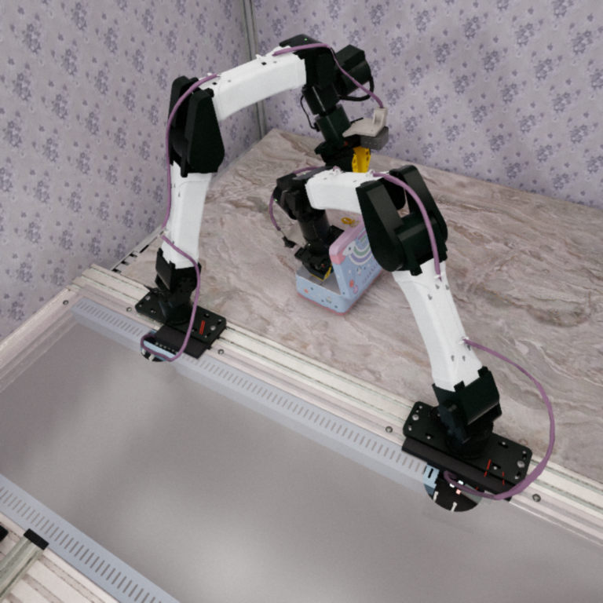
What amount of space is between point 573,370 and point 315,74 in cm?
71.1

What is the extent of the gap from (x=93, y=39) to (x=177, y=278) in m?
0.52

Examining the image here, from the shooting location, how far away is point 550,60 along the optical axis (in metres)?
1.11

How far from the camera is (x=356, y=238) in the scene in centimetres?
98.3

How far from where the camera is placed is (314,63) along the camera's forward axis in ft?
2.80

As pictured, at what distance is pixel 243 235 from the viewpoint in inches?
49.96

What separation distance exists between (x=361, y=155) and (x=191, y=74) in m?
0.58

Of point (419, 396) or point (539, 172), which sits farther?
point (539, 172)

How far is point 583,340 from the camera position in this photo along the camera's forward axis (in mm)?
996

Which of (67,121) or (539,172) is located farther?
(539,172)

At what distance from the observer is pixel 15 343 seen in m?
1.07

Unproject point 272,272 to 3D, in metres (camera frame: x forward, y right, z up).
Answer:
(1.173, -0.068, 0.066)

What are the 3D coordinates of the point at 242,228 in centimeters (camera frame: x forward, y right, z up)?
(128.8, -15.0, 18.5)

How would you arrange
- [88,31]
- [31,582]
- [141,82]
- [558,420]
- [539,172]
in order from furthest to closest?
[539,172] > [141,82] > [88,31] > [558,420] > [31,582]

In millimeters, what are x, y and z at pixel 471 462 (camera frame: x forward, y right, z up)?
(817, 272, -258)

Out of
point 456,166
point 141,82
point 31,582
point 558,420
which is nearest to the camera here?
point 31,582

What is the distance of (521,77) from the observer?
1.17 meters

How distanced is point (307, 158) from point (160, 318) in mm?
694

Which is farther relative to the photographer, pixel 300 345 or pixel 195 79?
pixel 300 345

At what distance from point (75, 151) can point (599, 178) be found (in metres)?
1.21

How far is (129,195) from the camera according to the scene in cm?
126.3

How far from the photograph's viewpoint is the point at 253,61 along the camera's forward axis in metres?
0.83

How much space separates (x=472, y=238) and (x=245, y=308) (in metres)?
0.56
